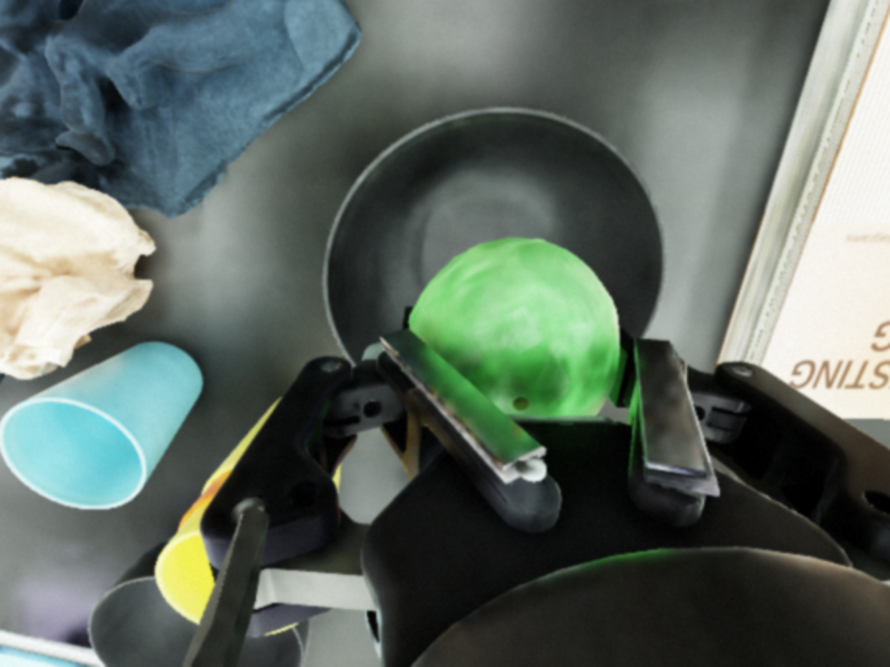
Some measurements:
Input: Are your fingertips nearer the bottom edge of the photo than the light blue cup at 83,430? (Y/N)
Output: N
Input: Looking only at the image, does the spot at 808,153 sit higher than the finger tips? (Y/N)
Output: Y
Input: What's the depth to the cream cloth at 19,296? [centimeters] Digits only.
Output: 21.2
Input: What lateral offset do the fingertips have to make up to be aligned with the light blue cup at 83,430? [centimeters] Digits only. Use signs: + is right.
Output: -25.3
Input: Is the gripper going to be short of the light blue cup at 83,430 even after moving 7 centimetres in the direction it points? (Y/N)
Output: N
